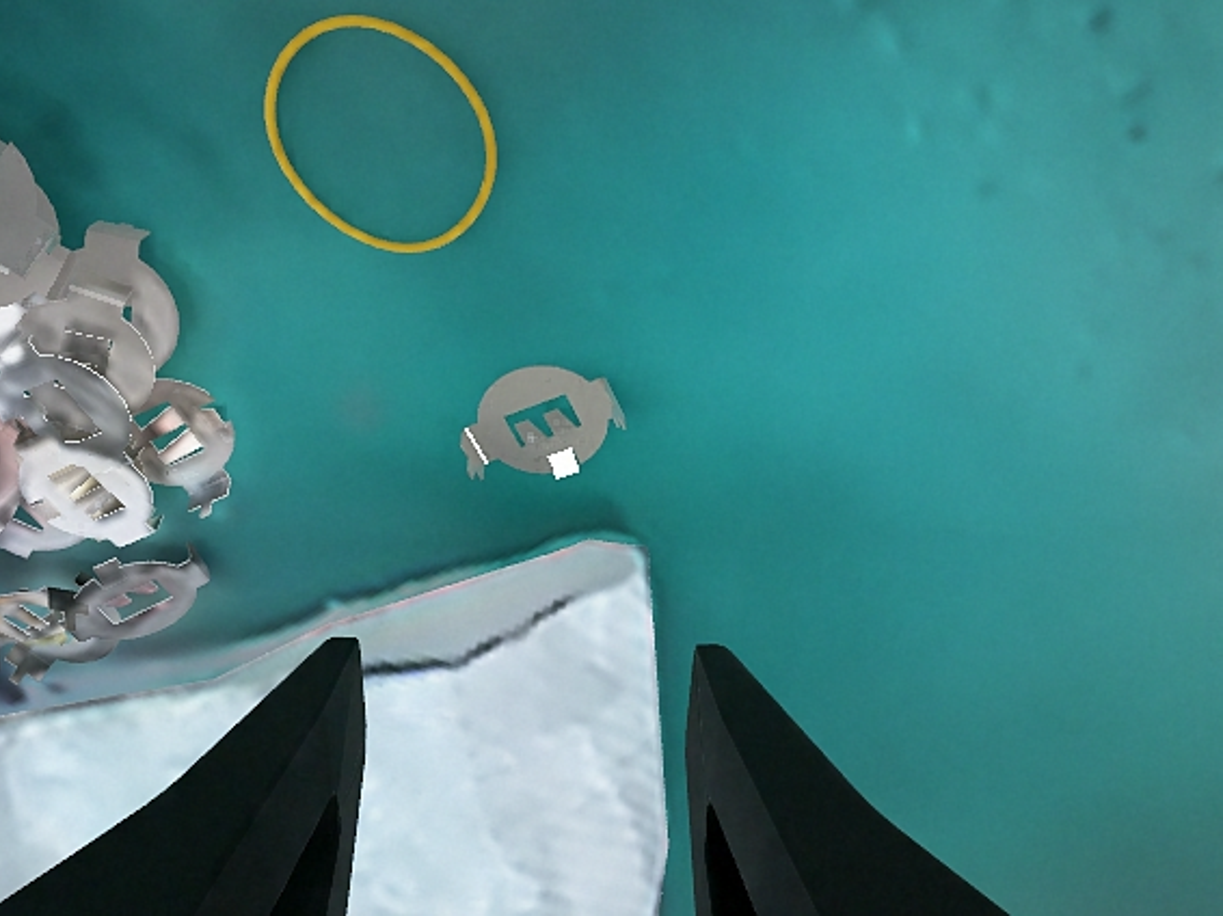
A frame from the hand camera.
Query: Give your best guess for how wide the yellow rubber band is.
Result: roughly 2.9 centimeters
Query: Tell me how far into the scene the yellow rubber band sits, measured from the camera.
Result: roughly 13.4 centimeters
